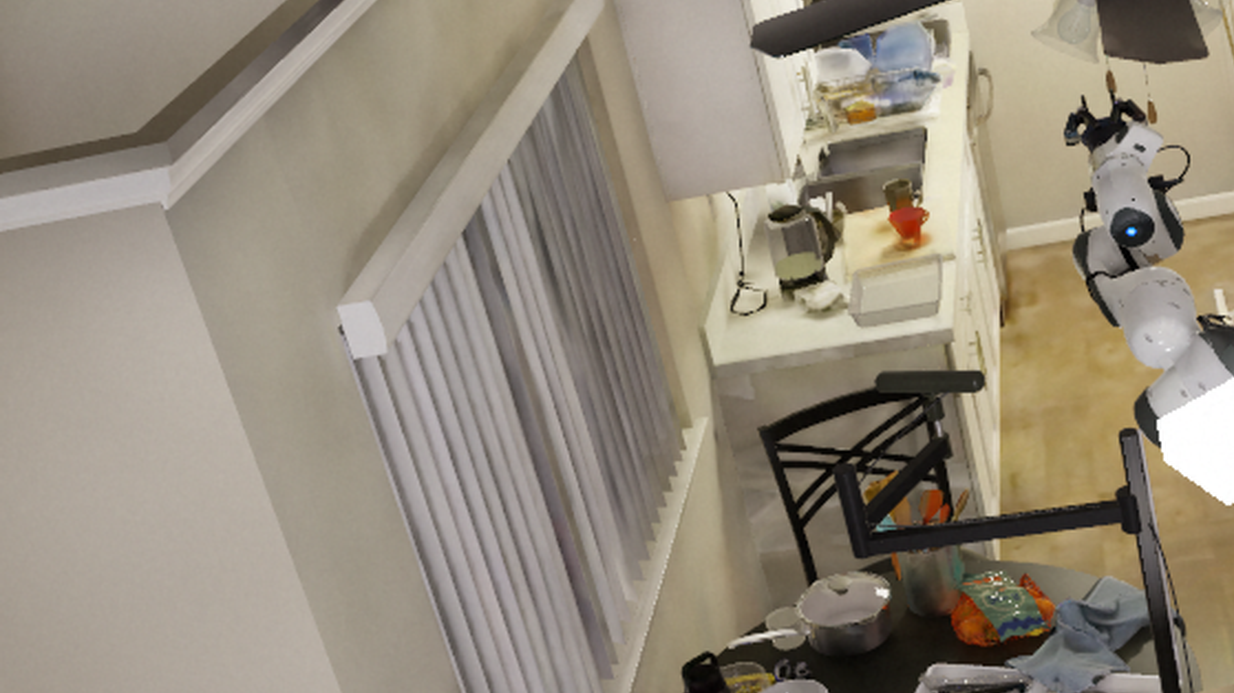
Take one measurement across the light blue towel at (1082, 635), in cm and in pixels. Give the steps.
Physical size ≈ 17.5 cm
Opposite edges: (1057, 612), (1120, 670)
Size in the image = √((1120 − 1057)² + (670 − 612)²) = 86 px
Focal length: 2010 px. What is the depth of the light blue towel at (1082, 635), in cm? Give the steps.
Distance = focal length × physical size / size in the image = 2010 × 17.5 / 86 = 409.0 cm
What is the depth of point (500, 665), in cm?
336.3
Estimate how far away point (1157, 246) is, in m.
3.194
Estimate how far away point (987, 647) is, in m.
4.051
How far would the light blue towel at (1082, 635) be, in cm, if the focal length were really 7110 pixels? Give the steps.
Distance = focal length × physical size / size in the image = 7110 × 17.5 / 86 = 1446.8 cm
